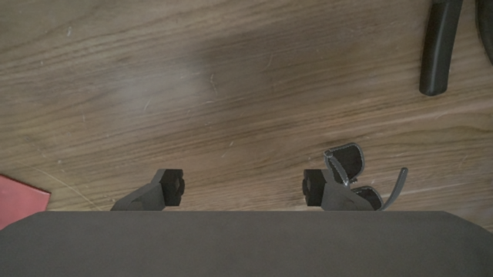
What left-right shift would put the TCP in line with the black grip trainer at pixel (435, 40), in m? Roughly is fine. Return JSON. Use signs: + is left.
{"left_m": -0.17}
Sideways and up-down adjustment to point the claw at the point at (126, 181), in m? Roughly is fine. Return JSON. Use signs: + is left and down.
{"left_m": 0.14, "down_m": 0.08}
Is the target, the point at (38, 164), left or right of where the fingers are? Return JSON.
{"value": "left"}
In this picture, how far from the camera is the black grip trainer at pixel (435, 40), in m? Roughly is fine. Return JSON.
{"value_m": 0.22}
Can you tell me the distance from the gripper's fingers to the point at (73, 33), in m? Roughly is fine. Return JSON.
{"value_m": 0.20}
How far forward until the jaws are level with the point at (126, 181), in m? Roughly is fine. Return JSON.
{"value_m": 0.10}
